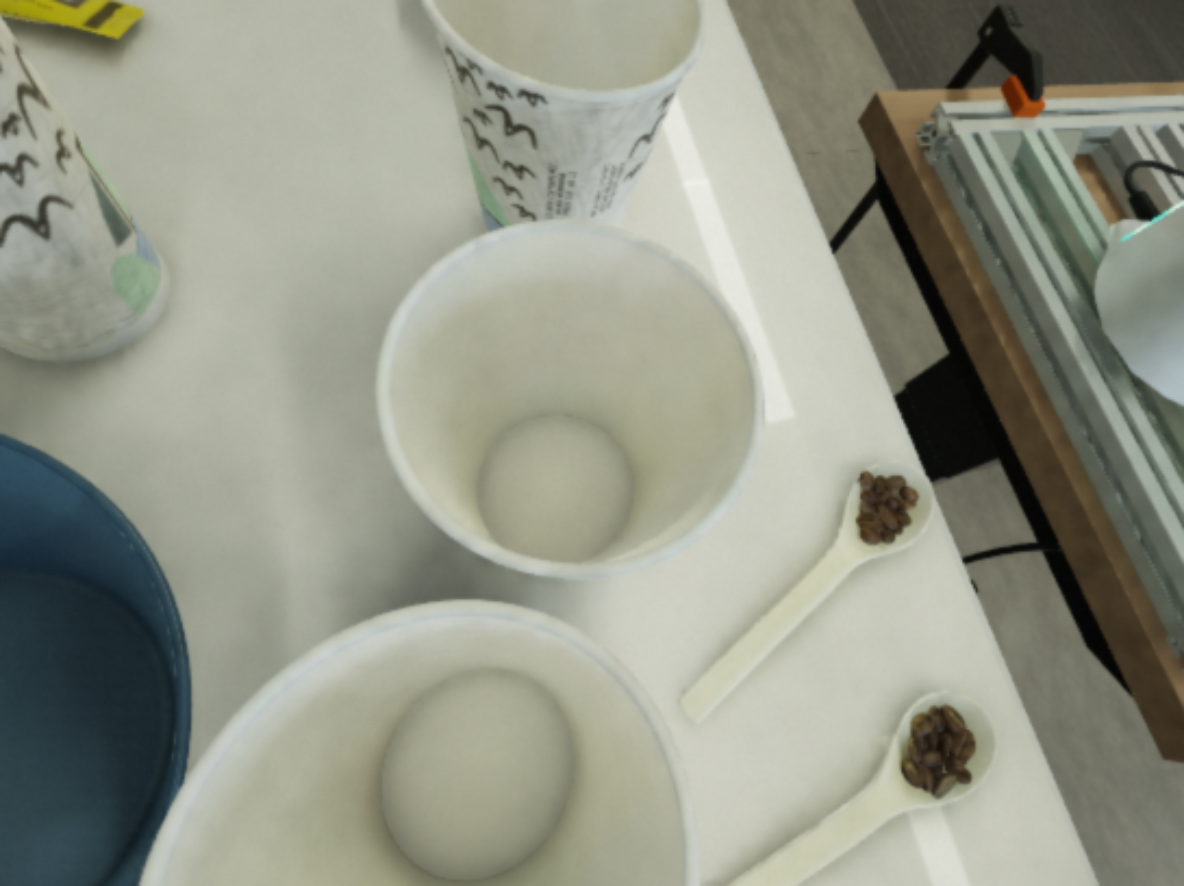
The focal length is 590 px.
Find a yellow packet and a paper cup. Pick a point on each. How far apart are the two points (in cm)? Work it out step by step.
Yellow packet: at (61, 5), depth ~ 25.9 cm
Paper cup: at (592, 444), depth ~ 23.7 cm
Gap in the image plane ~ 30.5 cm
Depth gap = 25.9 - 23.7 = 2.2 cm
Straight-line distance = sqrt(gap in the image plane**2 + depth gap**2) = sqrt(30.5**2 + 2.2**2) = 30.6 cm
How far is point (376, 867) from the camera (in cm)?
16.2
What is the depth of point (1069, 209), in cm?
51.4
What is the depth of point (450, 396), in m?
0.17
